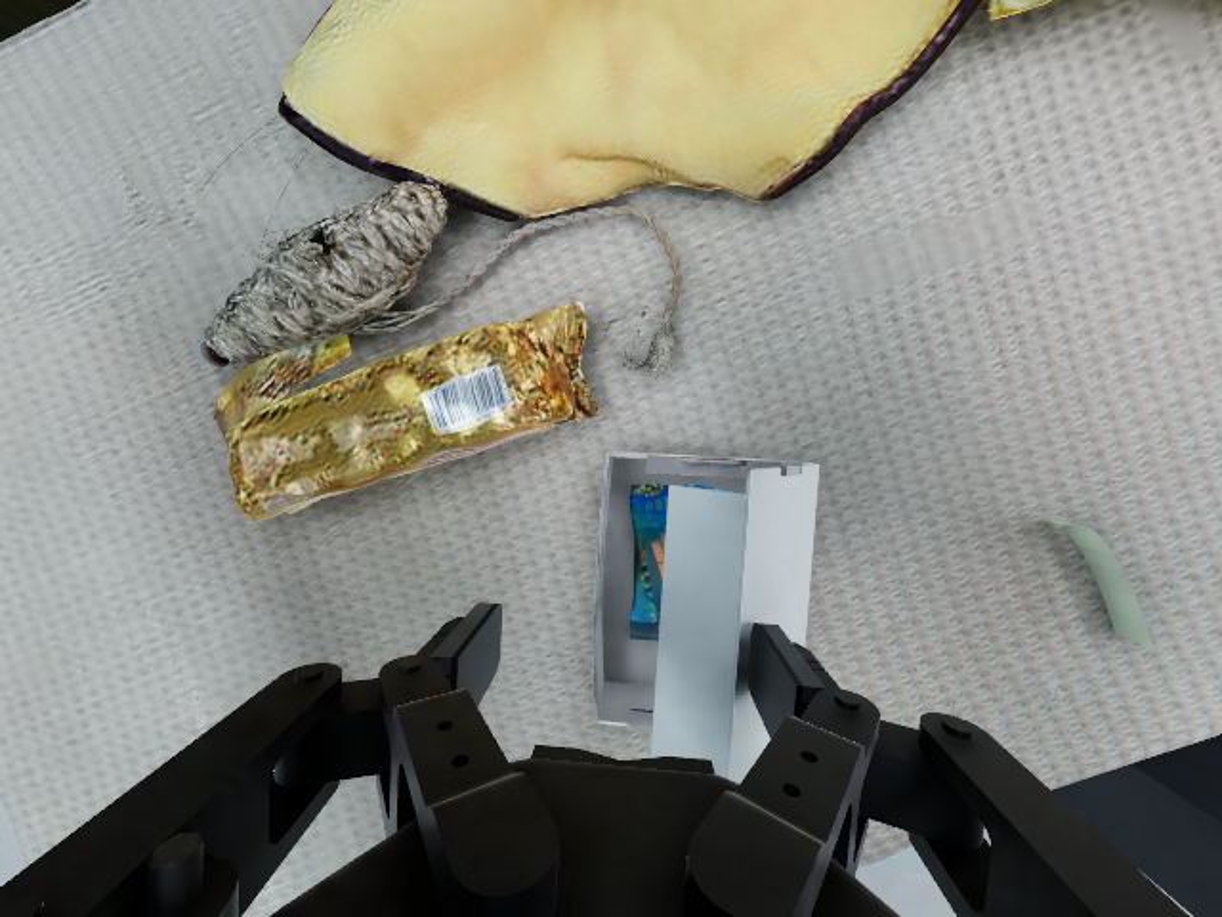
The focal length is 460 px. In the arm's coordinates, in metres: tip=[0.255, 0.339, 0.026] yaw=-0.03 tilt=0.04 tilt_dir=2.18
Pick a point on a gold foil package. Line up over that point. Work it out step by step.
Gold foil package: at (434, 394)
Where the gripper would land: (631, 556)
Gap right in the image ~ -0.091 m
Gap up in the image ~ 0.078 m
Image right, in the arm's axes = (cos(yaw), sin(yaw)) = (cos(-0.03), sin(-0.03)) = (1.000, -0.030)
Image up, in the arm's axes = (-sin(yaw), cos(yaw)) = (0.030, 1.000)
Move = gap right * image right + gap up * image up = -0.091 * (1.000, -0.030) + 0.078 * (0.030, 1.000) = (-0.089, 0.081) m
New position = tip + move = (0.255, 0.339) + (-0.089, 0.081) = (0.166, 0.420) m
Length of the move = sqrt((-0.089)**2 + 0.081**2) = 0.120 m
Lined up before moving (within 0.02 m)? 0.120 >= 0.02, so no
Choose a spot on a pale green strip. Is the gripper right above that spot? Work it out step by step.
Pale green strip: at (1123, 602)
Where the gripper would land: (631, 556)
Gap right in the image ~ 0.240 m
Gap up in the image ~ -0.002 m
Image right, in the arm's axes = (cos(yaw), sin(yaw)) = (cos(-0.03), sin(-0.03)) = (1.000, -0.030)
Image up, in the arm's axes = (-sin(yaw), cos(yaw)) = (0.030, 1.000)
Move = gap right * image right + gap up * image up = 0.240 * (1.000, -0.030) + (-0.002) * (0.030, 1.000) = (0.240, -0.009) m
New position = tip + move = (0.255, 0.339) + (0.240, -0.009) = (0.495, 0.330) m
Length of the move = sqrt(0.240**2 + (-0.009)**2) = 0.240 m
Lined up (within 0.02 m)? 0.240 >= 0.02, so no
